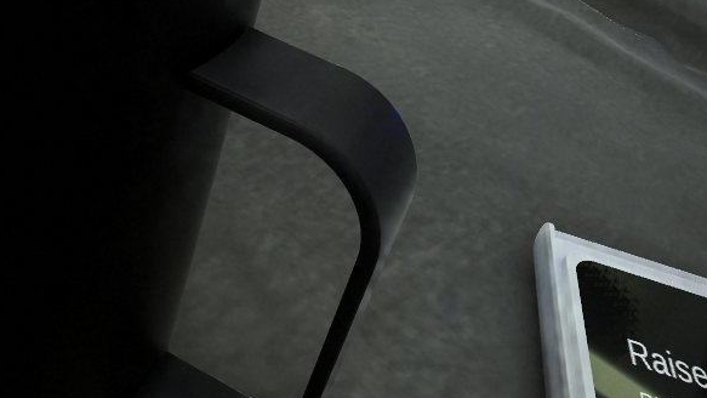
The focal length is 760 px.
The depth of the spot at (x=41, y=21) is 2.4 inches.
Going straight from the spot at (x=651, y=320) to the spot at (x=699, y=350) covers 0.4 inches.
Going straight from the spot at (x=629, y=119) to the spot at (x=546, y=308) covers 5.6 inches.
